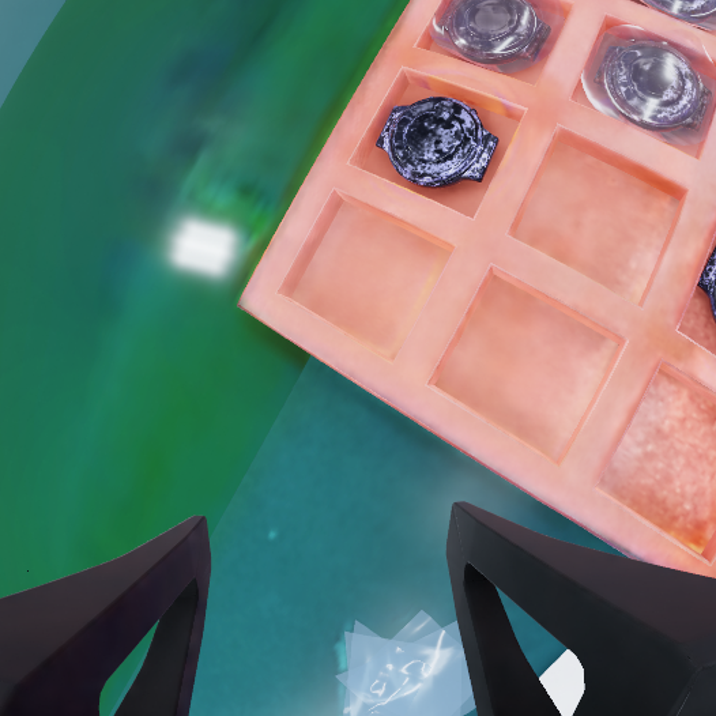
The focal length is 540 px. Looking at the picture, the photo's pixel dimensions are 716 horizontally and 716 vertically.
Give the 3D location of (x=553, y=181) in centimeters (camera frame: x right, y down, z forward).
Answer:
(9.0, -7.8, 22.5)

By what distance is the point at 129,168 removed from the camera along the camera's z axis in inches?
12.54

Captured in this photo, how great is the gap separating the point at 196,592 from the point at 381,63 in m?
0.245

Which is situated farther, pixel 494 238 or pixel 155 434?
pixel 155 434

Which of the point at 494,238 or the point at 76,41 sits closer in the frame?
the point at 494,238

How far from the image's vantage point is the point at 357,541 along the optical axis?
0.251 metres

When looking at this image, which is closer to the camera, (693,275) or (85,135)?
(693,275)

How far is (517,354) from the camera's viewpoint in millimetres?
226

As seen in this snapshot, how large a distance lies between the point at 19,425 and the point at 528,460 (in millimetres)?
332

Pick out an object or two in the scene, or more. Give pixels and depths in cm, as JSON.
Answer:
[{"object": "wrapped watch", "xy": [614, 82], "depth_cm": 20.6}, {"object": "clear plastic bag", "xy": [395, 701], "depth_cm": 22.4}]

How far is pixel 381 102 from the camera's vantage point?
0.785 ft

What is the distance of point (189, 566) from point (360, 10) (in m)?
0.310

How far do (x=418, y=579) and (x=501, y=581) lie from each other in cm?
17.2

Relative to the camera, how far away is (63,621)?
0.164 feet

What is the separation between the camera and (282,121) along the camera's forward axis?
11.22 inches

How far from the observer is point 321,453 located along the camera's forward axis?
26.0 cm

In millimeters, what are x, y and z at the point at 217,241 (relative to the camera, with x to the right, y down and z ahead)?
(-79, -65, 290)

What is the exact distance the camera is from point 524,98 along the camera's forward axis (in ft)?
0.711
